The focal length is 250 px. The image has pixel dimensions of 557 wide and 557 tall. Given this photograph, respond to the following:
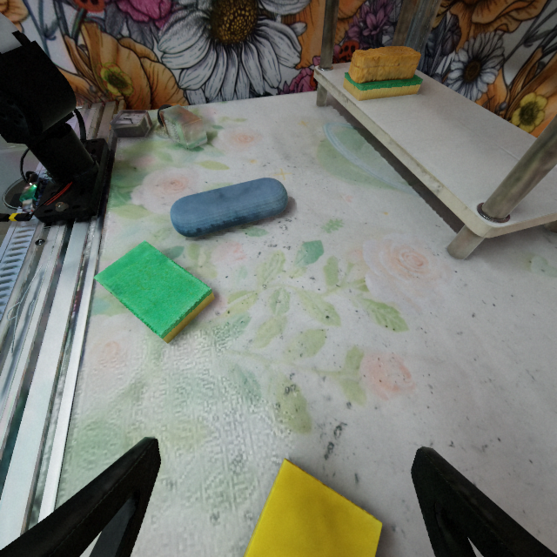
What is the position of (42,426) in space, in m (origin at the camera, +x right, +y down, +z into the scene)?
(-0.200, 0.125, 0.210)

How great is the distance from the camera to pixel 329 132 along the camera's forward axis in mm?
495

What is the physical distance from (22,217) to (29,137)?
0.339ft

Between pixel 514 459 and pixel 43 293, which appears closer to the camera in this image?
pixel 514 459

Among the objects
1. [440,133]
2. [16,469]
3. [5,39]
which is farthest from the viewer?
[440,133]

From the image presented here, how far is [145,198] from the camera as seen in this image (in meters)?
0.380

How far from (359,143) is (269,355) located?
43.5cm

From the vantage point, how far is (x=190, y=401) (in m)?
0.222

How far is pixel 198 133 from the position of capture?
1.474 ft

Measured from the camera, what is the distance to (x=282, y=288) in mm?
289

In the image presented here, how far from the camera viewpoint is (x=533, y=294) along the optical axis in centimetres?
28.3

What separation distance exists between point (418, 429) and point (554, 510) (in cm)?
9.8

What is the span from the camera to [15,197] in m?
0.421

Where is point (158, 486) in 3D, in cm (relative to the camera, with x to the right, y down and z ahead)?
(-9.1, 15.9, 18.9)

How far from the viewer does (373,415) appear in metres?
0.215

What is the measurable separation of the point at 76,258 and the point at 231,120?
406 millimetres

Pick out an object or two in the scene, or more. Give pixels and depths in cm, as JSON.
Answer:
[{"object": "blue-grey glasses case", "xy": [245, 202], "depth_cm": 32.1}, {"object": "green yellow cleaning sponge", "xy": [144, 286], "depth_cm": 26.5}, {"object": "orange cleaning sponge", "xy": [371, 68], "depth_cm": 39.9}, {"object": "small grey box", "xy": [130, 124], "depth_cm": 46.0}, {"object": "translucent container", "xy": [172, 119], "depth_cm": 43.3}]

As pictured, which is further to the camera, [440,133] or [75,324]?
[440,133]
